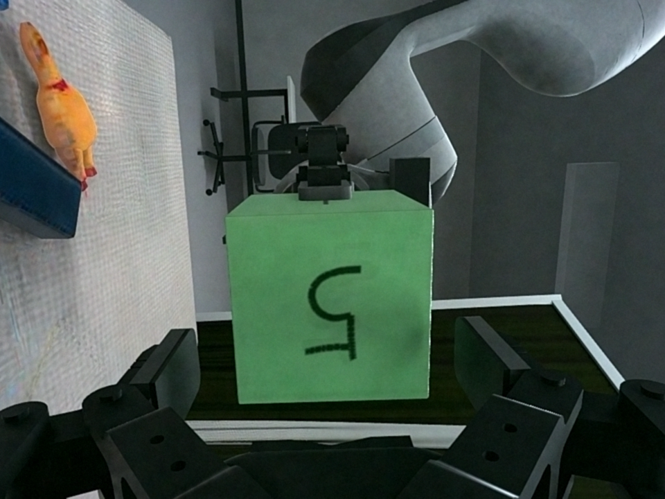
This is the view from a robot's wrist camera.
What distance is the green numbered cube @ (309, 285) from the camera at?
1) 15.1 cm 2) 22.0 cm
1) 15.1 cm
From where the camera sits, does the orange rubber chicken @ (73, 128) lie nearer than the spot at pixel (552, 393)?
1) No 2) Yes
1) No
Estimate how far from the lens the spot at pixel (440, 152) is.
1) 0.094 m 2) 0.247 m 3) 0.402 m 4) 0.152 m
3) 0.402 m
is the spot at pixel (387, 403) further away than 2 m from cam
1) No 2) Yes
1) No
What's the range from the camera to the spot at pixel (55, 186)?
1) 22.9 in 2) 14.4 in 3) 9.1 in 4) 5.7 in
2) 14.4 in
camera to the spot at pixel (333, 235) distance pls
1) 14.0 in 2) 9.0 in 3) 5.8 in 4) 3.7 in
3) 5.8 in
